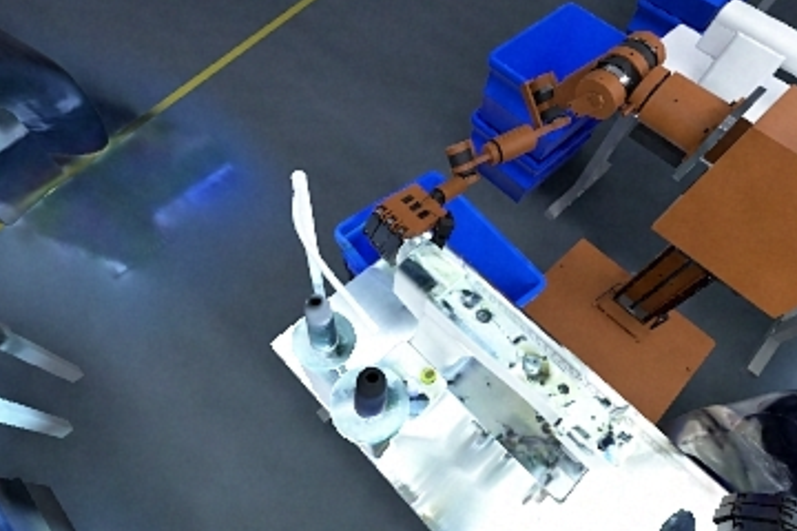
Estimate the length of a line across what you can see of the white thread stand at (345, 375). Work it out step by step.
Actual span ~ 24.9 cm
Endpoints: (299, 322), (396, 435)
Span in the image = sqrt((396 - 299)**2 + (435 - 322)**2) = 149 px
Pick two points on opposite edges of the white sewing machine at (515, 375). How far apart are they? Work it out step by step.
Actual span ~ 54.0 cm
Endpoints: (401, 261), (608, 468)
Span in the image = sqrt((608 - 401)**2 + (468 - 261)**2) = 293 px
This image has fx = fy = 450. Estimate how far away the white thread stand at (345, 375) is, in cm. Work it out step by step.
Depth = focal length * actual span / span in the image = 450 * 24.9 / 149 = 75.2 cm
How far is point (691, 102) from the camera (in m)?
0.84
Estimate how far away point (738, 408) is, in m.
1.44
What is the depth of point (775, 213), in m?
0.80
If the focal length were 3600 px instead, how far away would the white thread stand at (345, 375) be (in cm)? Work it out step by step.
Depth = focal length * actual span / span in the image = 3600 * 24.9 / 149 = 601.6 cm
